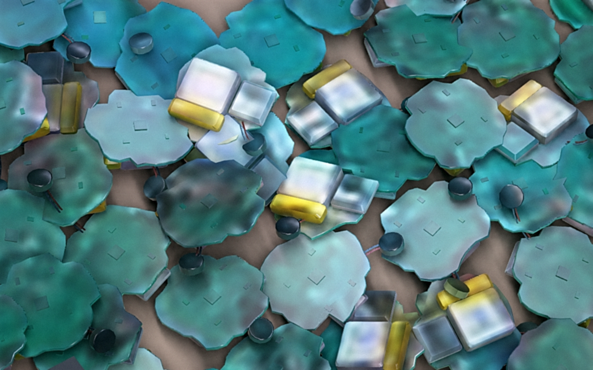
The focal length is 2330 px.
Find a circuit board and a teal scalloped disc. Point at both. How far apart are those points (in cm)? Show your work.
Circuit board: pixel (427, 40), depth ≈ 57.8 cm
Teal scalloped disc: pixel (209, 314), depth ≈ 54.4 cm
Gap across the image ≈ 8.5 cm
Depth gap = 57.8 - 54.4 = 3.4 cm
Straight-line distance = √(gap across the image² + depth gap²) = √(8.5² + 3.4²) = 9.2 cm
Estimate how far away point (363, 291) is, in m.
0.548
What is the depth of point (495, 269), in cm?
56.2
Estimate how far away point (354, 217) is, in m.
0.553
